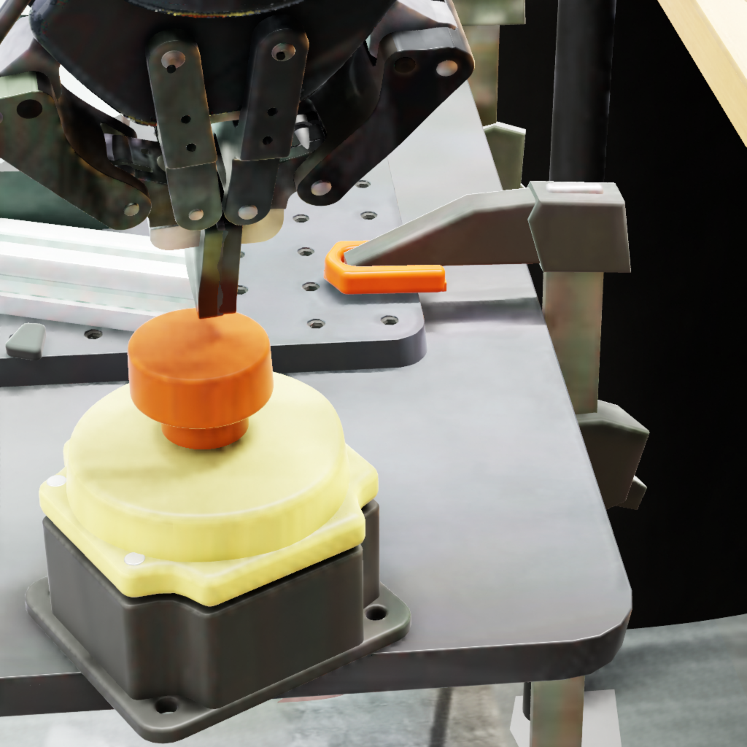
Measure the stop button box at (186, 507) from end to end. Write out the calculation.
Physical size ≈ 9.6 cm
Endpoints: (129, 381), (273, 698)
Size in the image = √((273 − 129)² + (698 − 381)²) = 348 px
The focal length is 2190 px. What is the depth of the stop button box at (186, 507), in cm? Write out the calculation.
Depth = focal length × physical size ÷ size in the image = 2190 × 9.6 ÷ 348 = 60.4 cm
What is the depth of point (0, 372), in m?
0.739
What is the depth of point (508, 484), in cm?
69.6
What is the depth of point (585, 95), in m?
1.540
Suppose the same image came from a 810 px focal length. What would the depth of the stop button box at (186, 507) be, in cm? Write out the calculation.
Depth = focal length × physical size ÷ size in the image = 810 × 9.6 ÷ 348 = 22.3 cm
